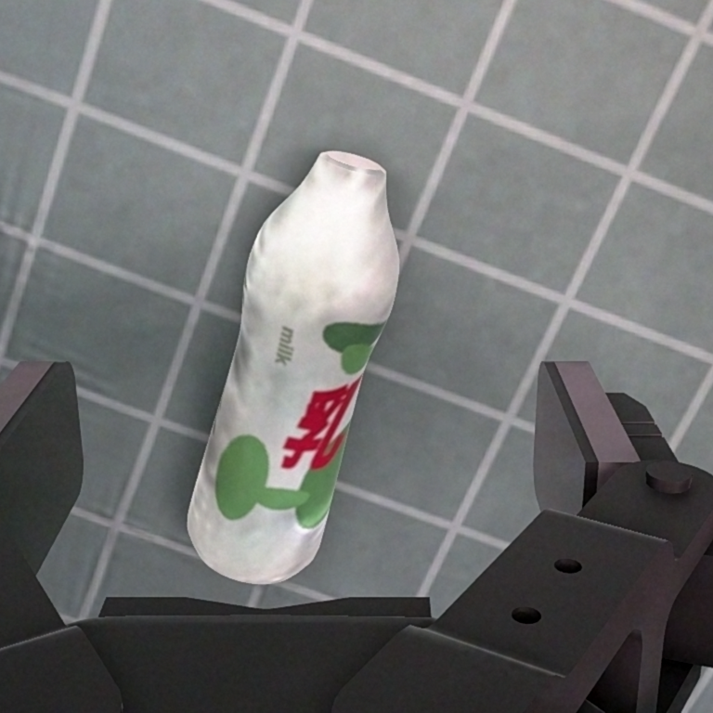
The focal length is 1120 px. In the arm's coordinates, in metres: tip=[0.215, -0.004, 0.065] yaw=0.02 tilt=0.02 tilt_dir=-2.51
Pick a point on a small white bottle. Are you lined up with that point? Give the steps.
Small white bottle: pixel (310, 351)
Where the gripper would land: (339, 235)
Error right in the picture ≈ -0.008 m
Error up in the picture ≈ -0.029 m
Picture right, in the arm's axes = (cos(yaw), sin(yaw)) = (cos(0.02), sin(0.02)) = (1.000, 0.020)
Picture up, in the arm's axes = (-sin(yaw), cos(yaw)) = (-0.020, 1.000)
Move = error right × picture right + error up × picture up = -0.008 × (1.000, 0.020) + (-0.029) × (-0.020, 1.000) = (-0.007, -0.029) m
Goal = tip + move = (0.215, -0.004) + (-0.007, -0.029) = (0.208, -0.033) m
Length of the move = √((-0.007)² + (-0.029)²) = 0.030 m
Lined up (within 0.02 m)? 0.030 ≥ 0.02, so no
